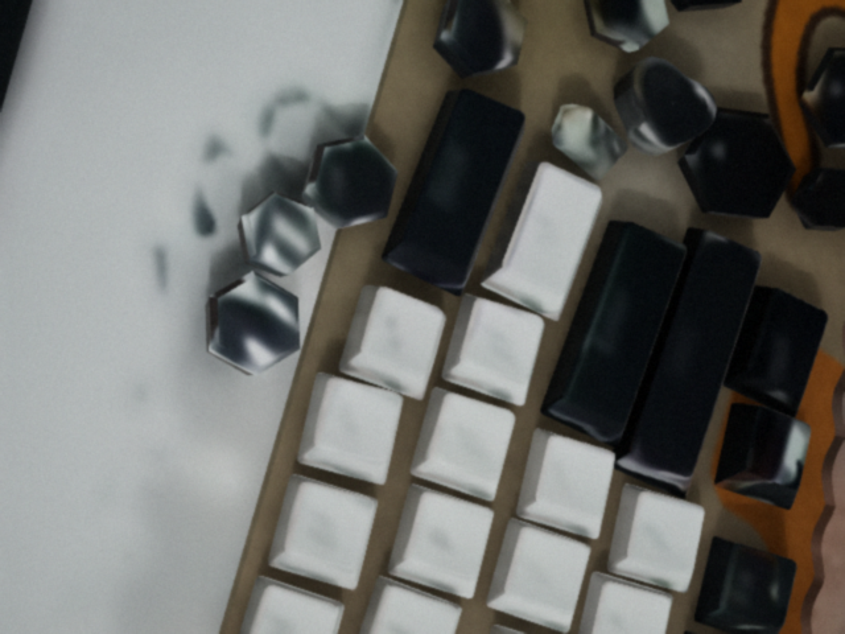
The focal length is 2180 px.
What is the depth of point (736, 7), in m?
0.426
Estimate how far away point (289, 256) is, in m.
0.378
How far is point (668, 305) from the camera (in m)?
0.405
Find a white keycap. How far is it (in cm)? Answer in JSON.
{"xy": [450, 525], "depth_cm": 37.8}
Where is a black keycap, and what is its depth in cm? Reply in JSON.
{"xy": [763, 583], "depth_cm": 39.4}
